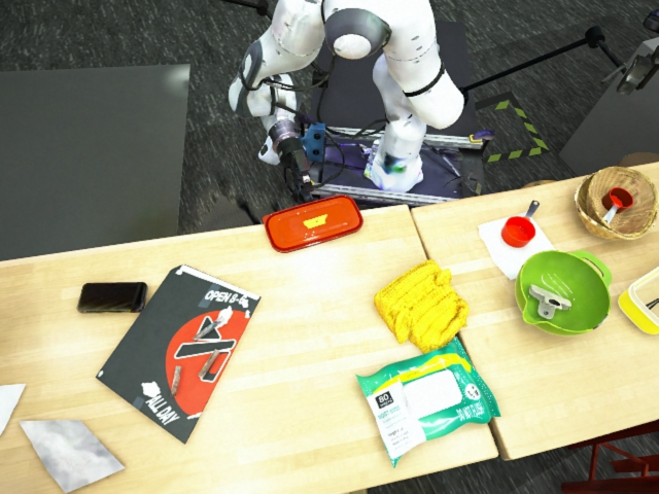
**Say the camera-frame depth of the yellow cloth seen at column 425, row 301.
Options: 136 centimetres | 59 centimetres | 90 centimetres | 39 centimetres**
90 centimetres

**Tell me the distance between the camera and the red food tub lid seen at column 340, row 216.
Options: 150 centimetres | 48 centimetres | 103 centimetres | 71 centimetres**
103 centimetres

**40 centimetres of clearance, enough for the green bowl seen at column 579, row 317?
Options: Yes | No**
Yes

